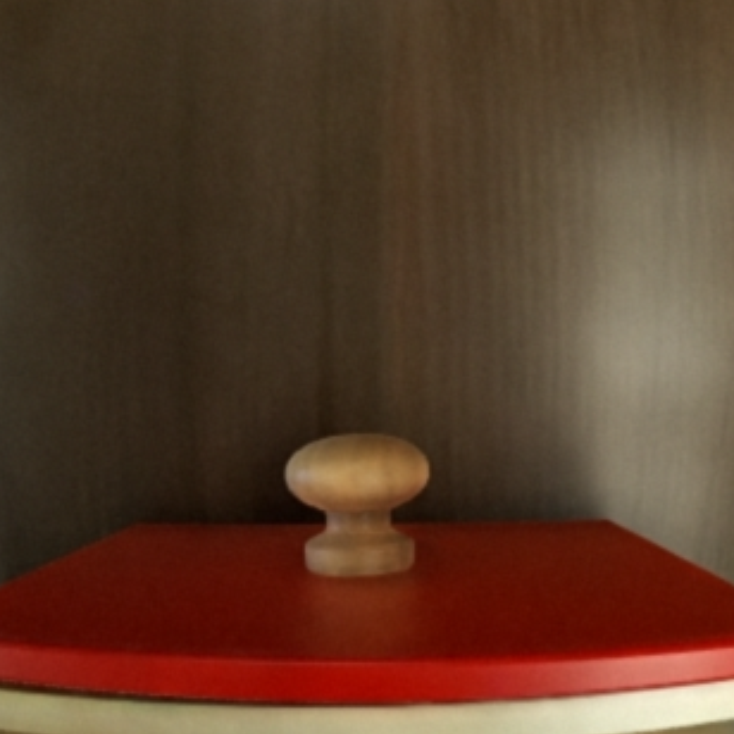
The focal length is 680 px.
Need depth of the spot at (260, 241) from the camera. 0.156 m
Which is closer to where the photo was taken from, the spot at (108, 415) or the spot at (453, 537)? the spot at (453, 537)
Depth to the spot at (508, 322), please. 0.154 m
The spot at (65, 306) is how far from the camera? 0.158 m
